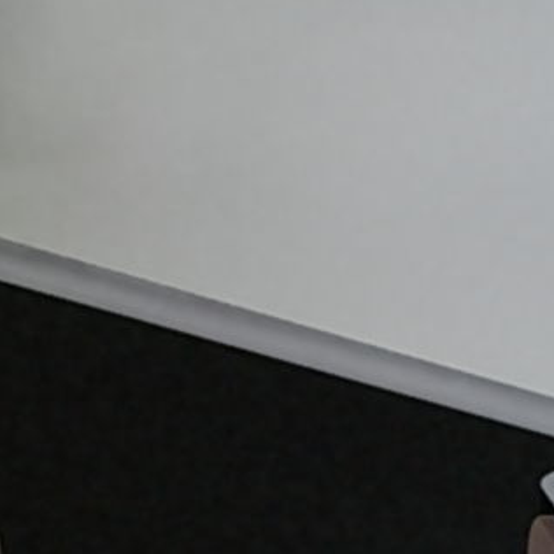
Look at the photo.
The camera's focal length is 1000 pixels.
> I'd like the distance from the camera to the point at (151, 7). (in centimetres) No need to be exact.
28
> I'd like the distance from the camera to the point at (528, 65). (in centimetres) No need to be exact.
29
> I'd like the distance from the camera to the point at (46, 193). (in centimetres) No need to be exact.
30
